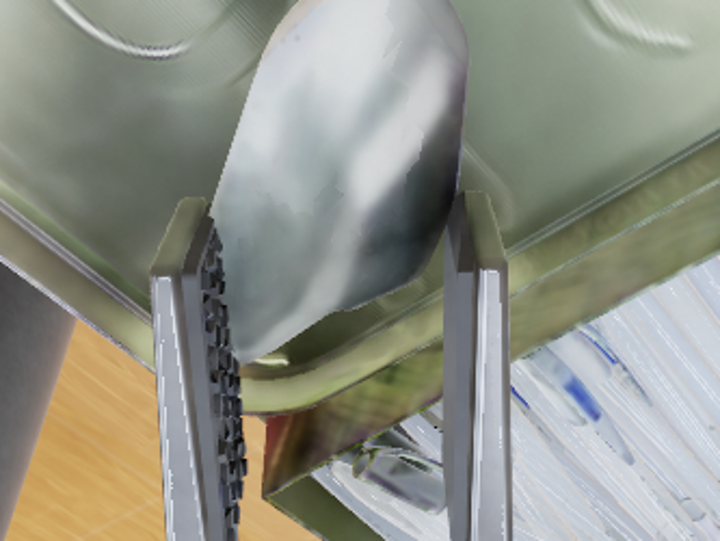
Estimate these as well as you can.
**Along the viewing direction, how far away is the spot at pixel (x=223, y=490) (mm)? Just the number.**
152

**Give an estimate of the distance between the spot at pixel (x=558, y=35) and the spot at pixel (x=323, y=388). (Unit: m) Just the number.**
0.120

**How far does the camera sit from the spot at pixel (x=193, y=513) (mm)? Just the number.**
149

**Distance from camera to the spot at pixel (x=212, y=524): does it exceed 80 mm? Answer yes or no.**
Yes.

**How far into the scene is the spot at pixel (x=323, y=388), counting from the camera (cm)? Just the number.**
28.9

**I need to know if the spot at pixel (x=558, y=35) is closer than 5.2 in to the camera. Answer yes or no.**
No.

